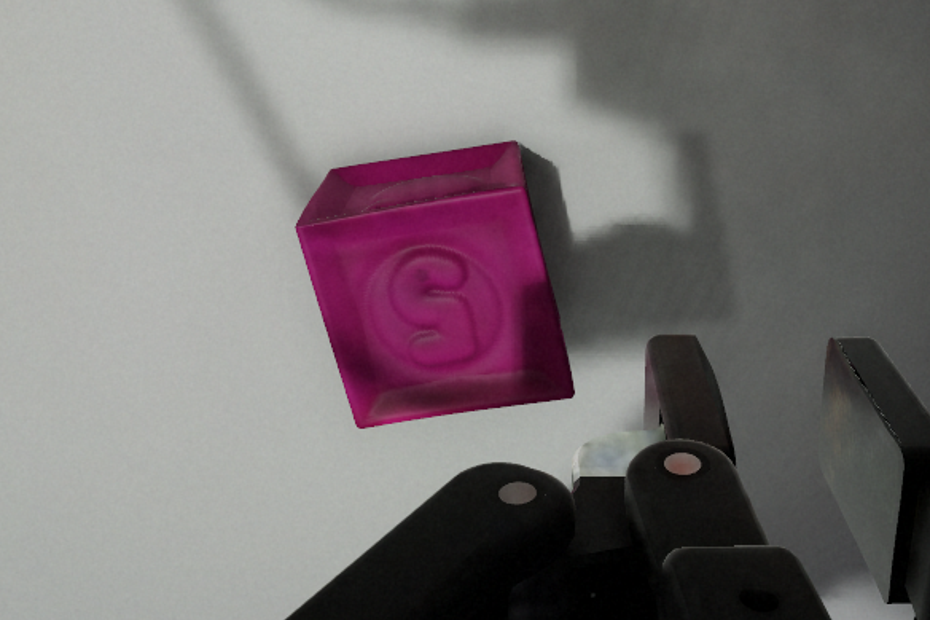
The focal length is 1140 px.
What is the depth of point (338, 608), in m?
0.101
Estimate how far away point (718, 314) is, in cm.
32.7
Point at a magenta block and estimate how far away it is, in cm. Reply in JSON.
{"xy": [421, 327], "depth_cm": 27.2}
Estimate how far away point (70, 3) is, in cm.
29.3
